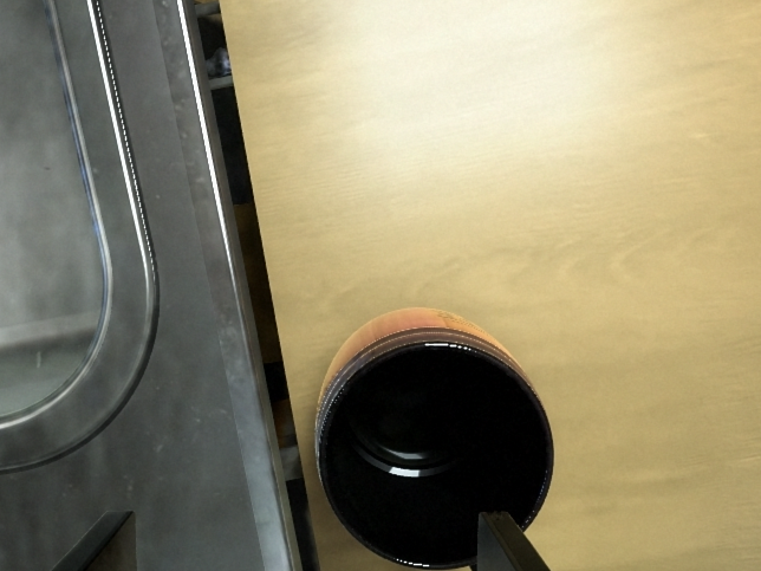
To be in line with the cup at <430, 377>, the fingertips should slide 2.4 inches to the right.
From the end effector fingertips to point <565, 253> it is 8.4 inches.
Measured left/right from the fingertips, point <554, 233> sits 4.9 inches to the right.
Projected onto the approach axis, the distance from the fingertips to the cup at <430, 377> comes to 5.8 inches.
